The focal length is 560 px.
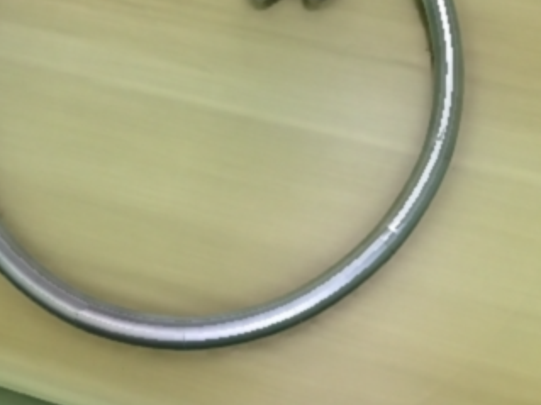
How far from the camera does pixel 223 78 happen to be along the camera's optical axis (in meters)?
0.296

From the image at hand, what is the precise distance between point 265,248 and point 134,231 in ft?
0.216

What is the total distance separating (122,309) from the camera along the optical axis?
0.879ft

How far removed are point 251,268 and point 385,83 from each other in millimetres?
116

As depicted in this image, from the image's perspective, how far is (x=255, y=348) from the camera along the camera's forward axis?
0.272 metres

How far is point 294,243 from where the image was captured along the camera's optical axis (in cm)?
27.8

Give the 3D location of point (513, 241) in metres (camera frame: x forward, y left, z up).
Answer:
(0.266, -0.115, -0.018)

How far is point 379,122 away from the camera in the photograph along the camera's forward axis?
11.12 inches

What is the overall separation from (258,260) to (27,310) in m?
0.113

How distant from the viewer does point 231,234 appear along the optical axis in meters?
0.282

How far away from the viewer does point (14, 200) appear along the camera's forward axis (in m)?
0.298

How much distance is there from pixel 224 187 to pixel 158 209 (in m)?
0.035

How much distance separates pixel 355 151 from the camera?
0.281 metres

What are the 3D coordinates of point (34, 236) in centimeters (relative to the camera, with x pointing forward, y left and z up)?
(29.3, 11.7, -1.6)

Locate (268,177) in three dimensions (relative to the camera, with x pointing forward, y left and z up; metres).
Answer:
(0.284, 0.001, 0.013)

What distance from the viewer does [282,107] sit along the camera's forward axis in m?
0.290

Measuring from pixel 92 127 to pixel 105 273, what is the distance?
0.076 metres
